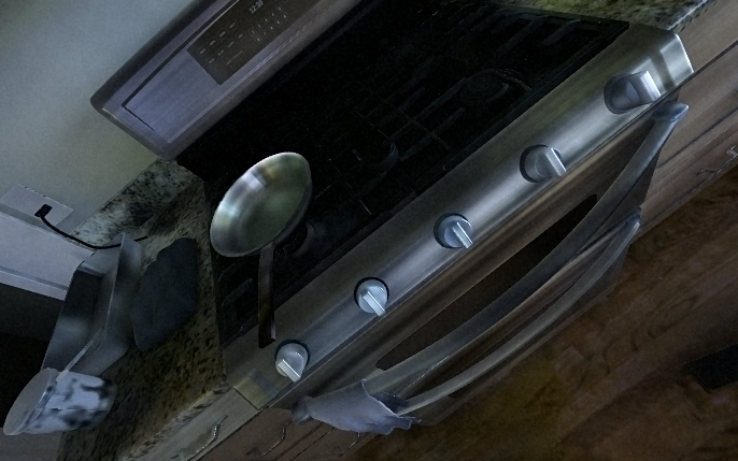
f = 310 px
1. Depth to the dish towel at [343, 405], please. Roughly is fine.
~0.45 m
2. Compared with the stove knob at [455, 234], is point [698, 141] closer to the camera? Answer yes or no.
no
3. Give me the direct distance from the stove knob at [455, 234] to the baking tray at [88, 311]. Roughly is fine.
~0.90 m
